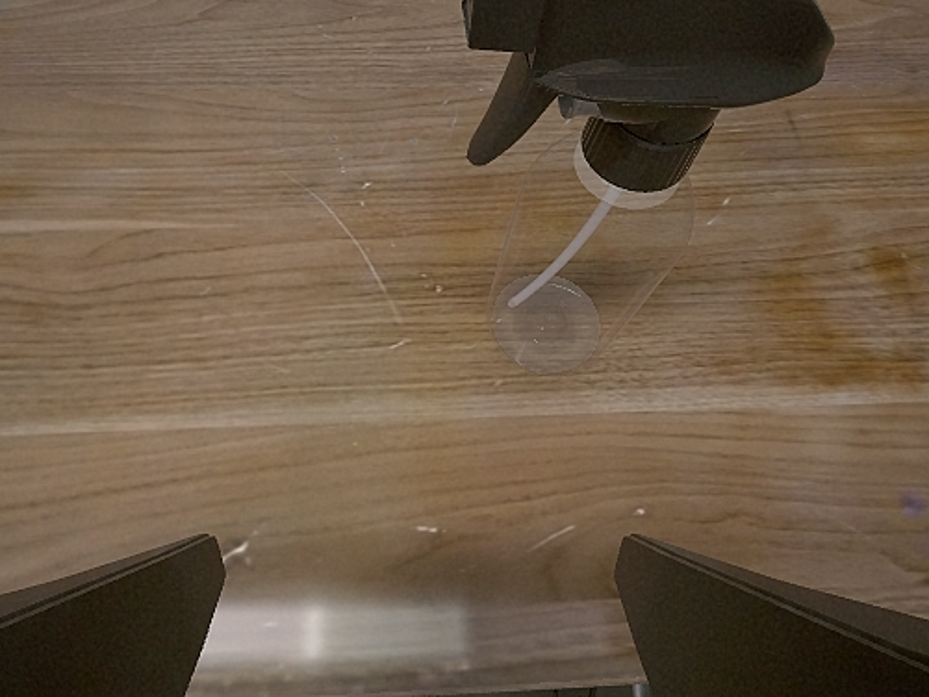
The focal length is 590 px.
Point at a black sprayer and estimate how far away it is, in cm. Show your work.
Pixel: (653, 91)
Edges: (502, 74), (823, 74)
Size in pixels = 823 - 502 = 321 px
Real size: about 7.8 cm
Depth = focal length * real size / size in pixels = 590 * 7.8 / 321 = 14.3 cm
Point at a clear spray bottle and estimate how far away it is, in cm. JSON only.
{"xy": [594, 228], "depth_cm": 18.1}
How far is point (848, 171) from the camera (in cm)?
33.6
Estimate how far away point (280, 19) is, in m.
0.373
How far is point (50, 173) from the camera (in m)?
0.319
